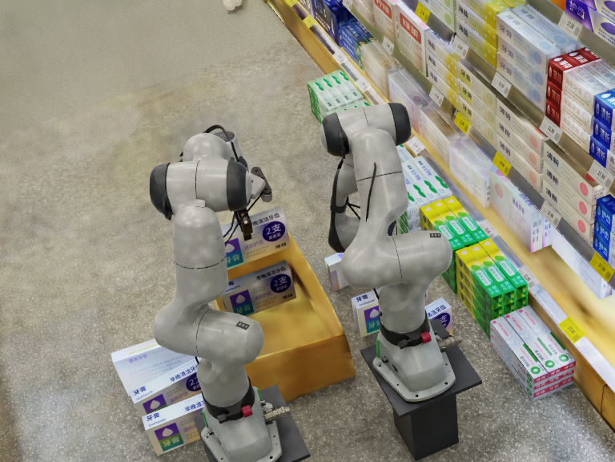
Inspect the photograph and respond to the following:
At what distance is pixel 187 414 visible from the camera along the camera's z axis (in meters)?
2.488

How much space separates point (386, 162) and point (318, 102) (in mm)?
1559

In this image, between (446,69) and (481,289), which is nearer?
(481,289)

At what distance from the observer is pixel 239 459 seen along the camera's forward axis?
2.083 meters

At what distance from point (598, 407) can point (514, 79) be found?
910 mm

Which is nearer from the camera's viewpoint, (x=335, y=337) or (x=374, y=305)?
(x=335, y=337)

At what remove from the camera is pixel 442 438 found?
239.2 centimetres

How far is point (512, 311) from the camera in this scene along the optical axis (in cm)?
261.5

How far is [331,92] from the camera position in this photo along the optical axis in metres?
3.502

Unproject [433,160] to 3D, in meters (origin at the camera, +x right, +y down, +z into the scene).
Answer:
(0.432, -0.240, 3.073)

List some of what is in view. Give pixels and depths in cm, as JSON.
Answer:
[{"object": "box", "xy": [239, 297], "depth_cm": 281.8}]

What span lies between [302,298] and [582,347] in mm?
909

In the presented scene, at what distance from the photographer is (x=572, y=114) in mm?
2150

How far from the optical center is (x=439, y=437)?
7.821 ft

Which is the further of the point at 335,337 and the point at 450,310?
the point at 450,310

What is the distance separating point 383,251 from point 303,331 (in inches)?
33.64

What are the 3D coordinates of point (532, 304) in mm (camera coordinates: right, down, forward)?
(652, 212, 2596)

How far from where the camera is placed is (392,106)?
211.6 centimetres
